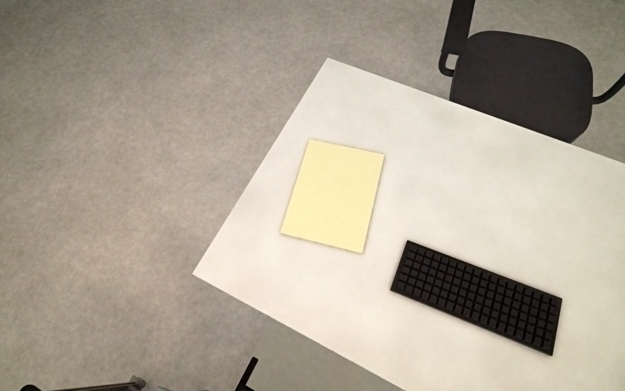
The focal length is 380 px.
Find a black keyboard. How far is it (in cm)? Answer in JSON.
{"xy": [412, 281], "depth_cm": 87.9}
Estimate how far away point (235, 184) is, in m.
1.827
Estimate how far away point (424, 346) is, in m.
0.841
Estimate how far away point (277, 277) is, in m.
0.918
